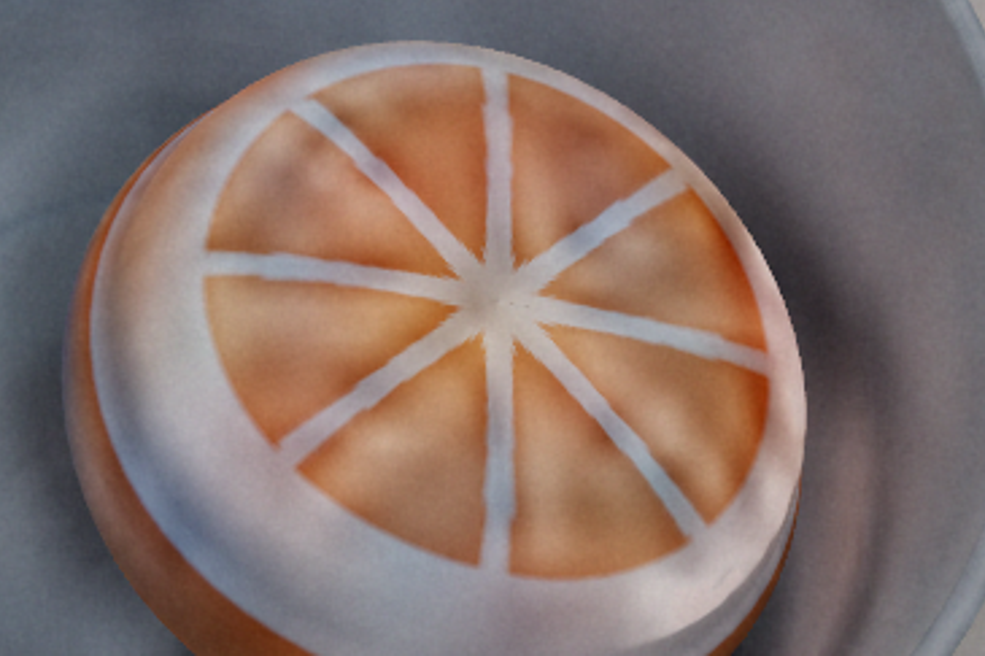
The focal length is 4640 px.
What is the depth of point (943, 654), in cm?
31.5
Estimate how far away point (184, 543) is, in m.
0.339
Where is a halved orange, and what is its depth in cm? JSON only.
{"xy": [317, 398], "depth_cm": 33.5}
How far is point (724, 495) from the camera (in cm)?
34.0
